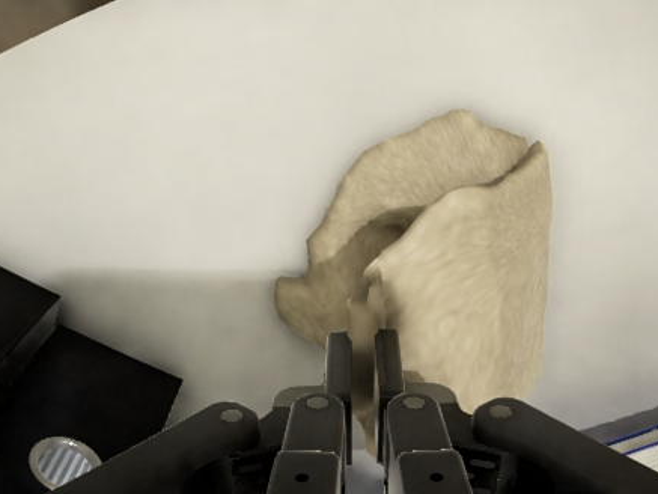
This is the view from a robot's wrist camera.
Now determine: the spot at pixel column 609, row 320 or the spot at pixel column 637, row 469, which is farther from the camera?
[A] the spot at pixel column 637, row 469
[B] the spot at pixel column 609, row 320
[B] the spot at pixel column 609, row 320
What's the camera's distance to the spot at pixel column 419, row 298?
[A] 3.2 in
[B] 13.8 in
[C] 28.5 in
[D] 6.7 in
[D] 6.7 in
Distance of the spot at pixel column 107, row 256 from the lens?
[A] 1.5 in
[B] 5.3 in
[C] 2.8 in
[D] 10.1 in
[D] 10.1 in
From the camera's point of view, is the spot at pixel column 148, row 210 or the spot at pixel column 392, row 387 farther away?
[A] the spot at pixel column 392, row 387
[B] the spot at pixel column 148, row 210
[B] the spot at pixel column 148, row 210
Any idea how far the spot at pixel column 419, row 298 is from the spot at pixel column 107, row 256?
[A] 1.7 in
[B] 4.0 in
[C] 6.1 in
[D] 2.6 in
[C] 6.1 in
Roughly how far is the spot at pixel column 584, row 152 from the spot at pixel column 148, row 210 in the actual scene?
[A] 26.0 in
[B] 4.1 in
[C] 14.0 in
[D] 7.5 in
[D] 7.5 in
